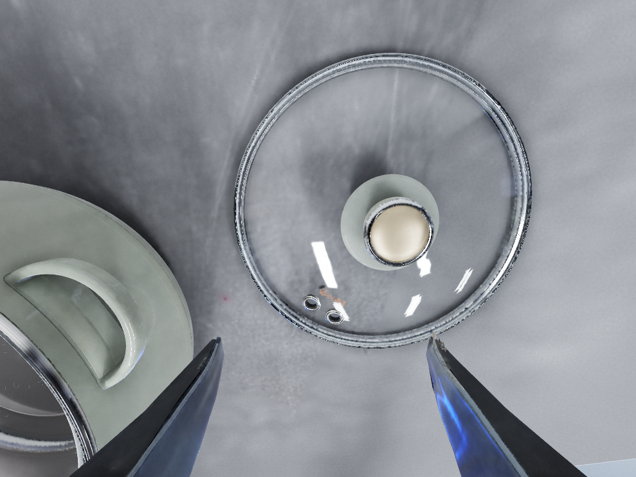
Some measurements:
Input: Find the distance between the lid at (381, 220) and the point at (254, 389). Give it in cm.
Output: ~22.0cm
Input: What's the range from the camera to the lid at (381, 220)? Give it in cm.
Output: ~18.6cm
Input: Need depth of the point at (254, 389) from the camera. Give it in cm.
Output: ~29.5cm
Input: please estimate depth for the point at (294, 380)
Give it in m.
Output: ~0.293m
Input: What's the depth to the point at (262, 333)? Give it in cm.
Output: ~28.0cm
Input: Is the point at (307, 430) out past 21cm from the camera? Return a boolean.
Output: true
